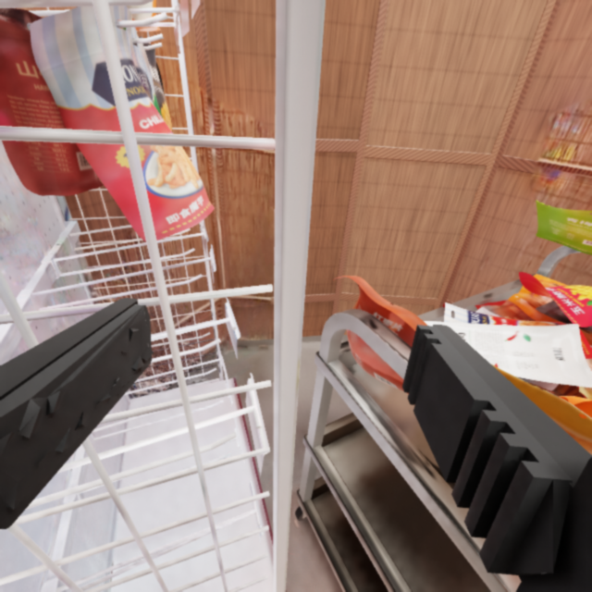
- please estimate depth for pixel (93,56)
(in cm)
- 31.9 cm
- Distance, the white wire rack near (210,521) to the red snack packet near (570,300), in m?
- 0.741 m
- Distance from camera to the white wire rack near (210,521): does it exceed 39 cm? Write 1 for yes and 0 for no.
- 0
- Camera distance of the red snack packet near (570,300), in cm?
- 61.5 cm
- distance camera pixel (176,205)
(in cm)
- 40.0 cm
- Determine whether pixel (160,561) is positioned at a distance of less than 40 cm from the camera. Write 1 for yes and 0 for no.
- 0
